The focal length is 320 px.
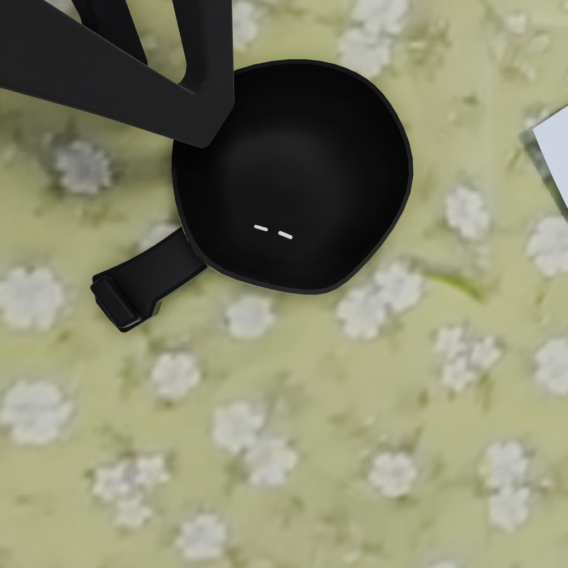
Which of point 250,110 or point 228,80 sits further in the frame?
point 250,110

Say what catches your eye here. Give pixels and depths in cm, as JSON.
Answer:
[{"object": "black rounded container", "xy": [281, 211], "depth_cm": 11.3}]

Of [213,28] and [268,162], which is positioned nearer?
[213,28]

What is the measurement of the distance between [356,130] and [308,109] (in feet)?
0.057

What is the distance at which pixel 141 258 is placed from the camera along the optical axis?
0.102m

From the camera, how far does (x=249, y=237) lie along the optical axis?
11.2 centimetres

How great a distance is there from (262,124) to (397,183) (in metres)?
0.049

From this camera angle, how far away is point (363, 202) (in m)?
0.111

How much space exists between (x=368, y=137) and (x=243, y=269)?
0.059 m

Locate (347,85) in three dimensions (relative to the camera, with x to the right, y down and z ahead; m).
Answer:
(0.019, -0.060, 0.097)

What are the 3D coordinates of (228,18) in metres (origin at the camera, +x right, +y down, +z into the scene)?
(-0.011, -0.051, 0.062)

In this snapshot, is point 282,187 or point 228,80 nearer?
point 228,80

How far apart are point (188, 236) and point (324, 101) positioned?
0.062 metres

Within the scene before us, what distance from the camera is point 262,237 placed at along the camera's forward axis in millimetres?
112

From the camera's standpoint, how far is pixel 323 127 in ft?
0.358

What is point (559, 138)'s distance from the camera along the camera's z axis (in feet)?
0.395

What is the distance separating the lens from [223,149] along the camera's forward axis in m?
0.107

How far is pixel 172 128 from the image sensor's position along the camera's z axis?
0.065m
